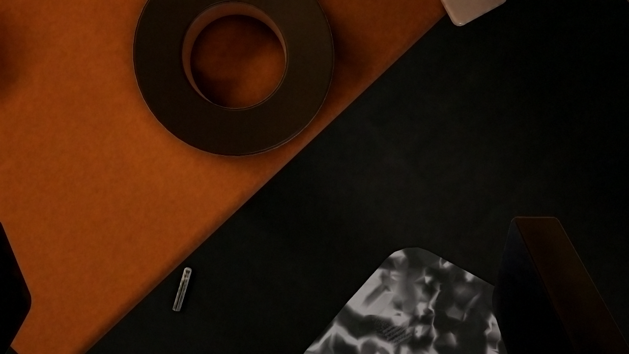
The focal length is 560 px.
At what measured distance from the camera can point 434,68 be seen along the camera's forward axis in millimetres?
768

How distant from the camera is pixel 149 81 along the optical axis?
182 millimetres

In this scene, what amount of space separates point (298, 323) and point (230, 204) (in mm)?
606

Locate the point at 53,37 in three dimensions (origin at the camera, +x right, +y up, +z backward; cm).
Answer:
(-9.2, 4.9, -19.7)

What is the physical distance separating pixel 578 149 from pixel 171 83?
73.7cm

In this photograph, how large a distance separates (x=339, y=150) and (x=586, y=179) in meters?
0.352

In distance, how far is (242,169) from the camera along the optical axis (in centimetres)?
20.5

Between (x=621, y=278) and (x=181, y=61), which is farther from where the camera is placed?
(x=621, y=278)

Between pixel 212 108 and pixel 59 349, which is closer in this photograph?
pixel 212 108

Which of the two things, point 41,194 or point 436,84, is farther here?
point 436,84

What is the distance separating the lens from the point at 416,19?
0.205m

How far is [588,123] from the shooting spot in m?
0.788

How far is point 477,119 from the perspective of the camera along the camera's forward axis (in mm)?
777

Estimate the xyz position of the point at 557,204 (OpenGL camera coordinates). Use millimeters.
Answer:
(343, -39, -793)

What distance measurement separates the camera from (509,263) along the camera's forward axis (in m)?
0.095

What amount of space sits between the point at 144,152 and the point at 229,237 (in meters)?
0.574

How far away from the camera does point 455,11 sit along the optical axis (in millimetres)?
203

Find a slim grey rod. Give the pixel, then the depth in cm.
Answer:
(186, 274), 75.5 cm
